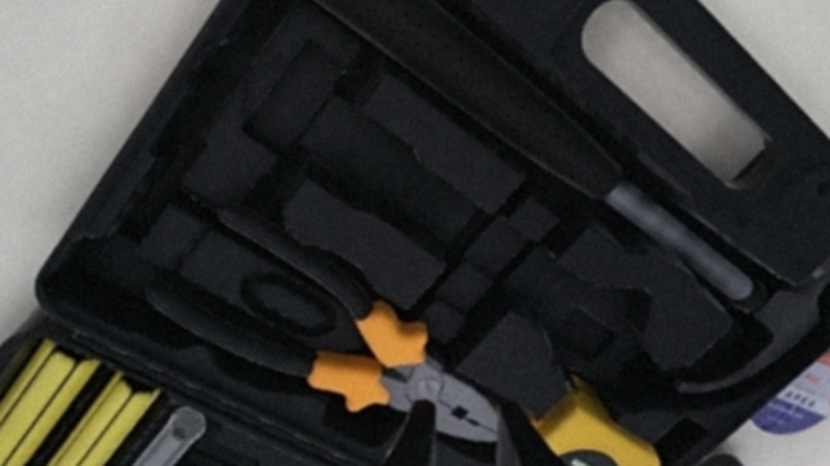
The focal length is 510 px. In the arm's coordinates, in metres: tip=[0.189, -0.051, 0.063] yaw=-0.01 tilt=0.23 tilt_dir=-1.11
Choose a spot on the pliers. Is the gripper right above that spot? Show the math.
Pliers: pixel (406, 366)
Where the gripper would land: (433, 280)
Gap right in the picture ≈ -0.013 m
Gap up in the picture ≈ -0.028 m
Picture right, in the arm's axes = (cos(yaw), sin(yaw)) = (cos(-0.01), sin(-0.01)) = (1.000, -0.010)
Picture up, in the arm's axes = (-sin(yaw), cos(yaw)) = (0.010, 1.000)
Move = gap right × picture right + gap up × picture up = -0.013 × (1.000, -0.010) + (-0.028) × (0.010, 1.000) = (-0.013, -0.028) m
Target = tip + move = (0.189, -0.051) + (-0.013, -0.028) = (0.176, -0.079) m
Length of the move = √((-0.013)² + (-0.028)²) = 0.031 m
Lined up (within 0.02 m)? 0.031 ≥ 0.02, so no
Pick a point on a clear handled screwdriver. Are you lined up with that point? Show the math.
Clear handled screwdriver: pixel (168, 450)
Where the gripper would land: (433, 280)
Gap right in the picture ≈ -0.109 m
Gap up in the picture ≈ -0.061 m
Picture right, in the arm's axes = (cos(yaw), sin(yaw)) = (cos(-0.01), sin(-0.01)) = (1.000, -0.010)
Picture up, in the arm's axes = (-sin(yaw), cos(yaw)) = (0.010, 1.000)
Move = gap right × picture right + gap up × picture up = -0.109 × (1.000, -0.010) + (-0.061) × (0.010, 1.000) = (-0.110, -0.060) m
Target = tip + move = (0.189, -0.051) + (-0.110, -0.060) = (0.079, -0.111) m
Length of the move = √((-0.110)² + (-0.060)²) = 0.125 m
Lined up (within 0.02 m)? 0.125 ≥ 0.02, so no
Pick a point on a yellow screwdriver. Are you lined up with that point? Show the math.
Yellow screwdriver: pixel (47, 371)
Where the gripper would land: (433, 280)
Gap right in the picture ≈ -0.146 m
Gap up in the picture ≈ -0.019 m
Picture right, in the arm's axes = (cos(yaw), sin(yaw)) = (cos(-0.01), sin(-0.01)) = (1.000, -0.010)
Picture up, in the arm's axes = (-sin(yaw), cos(yaw)) = (0.010, 1.000)
Move = gap right × picture right + gap up × picture up = -0.146 × (1.000, -0.010) + (-0.019) × (0.010, 1.000) = (-0.146, -0.018) m
Target = tip + move = (0.189, -0.051) + (-0.146, -0.018) = (0.043, -0.069) m
Length of the move = √((-0.146)² + (-0.018)²) = 0.147 m
Lined up (within 0.02 m)? 0.147 ≥ 0.02, so no
